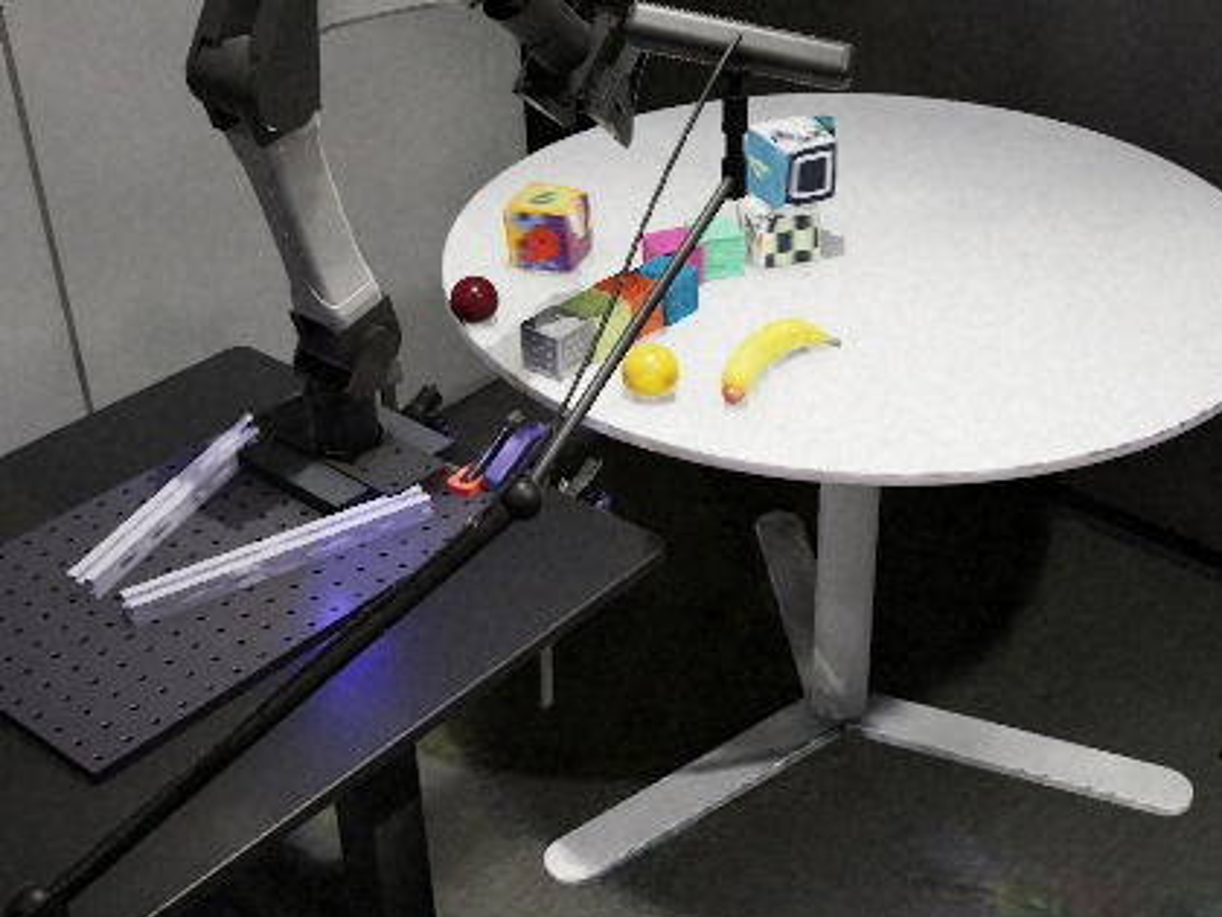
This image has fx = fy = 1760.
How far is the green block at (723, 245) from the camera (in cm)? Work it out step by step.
Real size ≈ 7.5 cm
Edge pixels: (723, 215), (723, 278)
Size in the image = 278 - 215 = 63 px
Distance = focal length * real size / size in the image = 1760 * 7.5 / 63 = 209.5 cm
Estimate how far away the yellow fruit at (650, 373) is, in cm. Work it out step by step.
Real size ≈ 5.6 cm
Edge pixels: (650, 343), (650, 398)
Size in the image = 398 - 343 = 55 px
Distance = focal length * real size / size in the image = 1760 * 5.6 / 55 = 179.2 cm
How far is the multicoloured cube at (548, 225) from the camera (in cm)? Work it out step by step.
Real size ≈ 10.3 cm
Edge pixels: (548, 184), (548, 270)
Size in the image = 270 - 184 = 86 px
Distance = focal length * real size / size in the image = 1760 * 10.3 / 86 = 210.8 cm
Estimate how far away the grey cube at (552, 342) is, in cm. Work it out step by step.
Real size ≈ 7.4 cm
Edge pixels: (542, 375), (564, 309)
Size in the image = sqrt((564 - 542)^2 + (375 - 309)^2) = 70 px
Distance = focal length * real size / size in the image = 1760 * 7.4 / 70 = 186.1 cm
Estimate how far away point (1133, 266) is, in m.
2.069
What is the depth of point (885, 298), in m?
1.993
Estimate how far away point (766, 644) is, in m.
2.626
